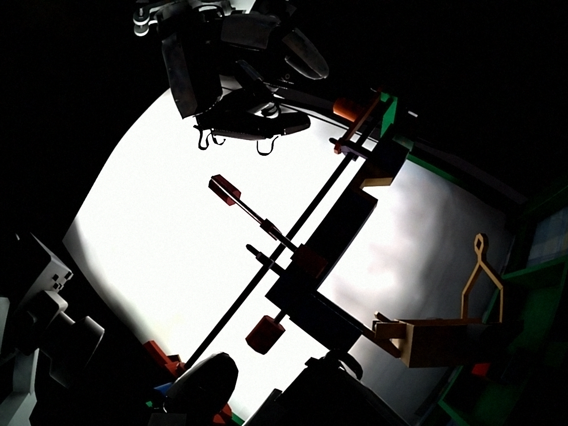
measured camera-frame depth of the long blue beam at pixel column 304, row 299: 195 mm
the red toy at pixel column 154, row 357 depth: 214 mm
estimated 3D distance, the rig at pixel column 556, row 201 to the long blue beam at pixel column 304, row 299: 299 mm
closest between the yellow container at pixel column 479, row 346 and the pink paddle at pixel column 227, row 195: The yellow container
